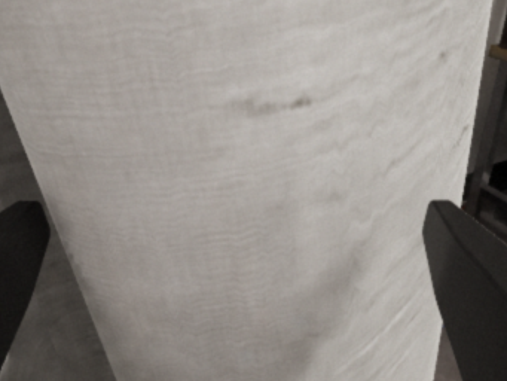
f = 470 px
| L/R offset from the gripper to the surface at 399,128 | right 0.04 m |
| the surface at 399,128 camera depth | 0.10 m |
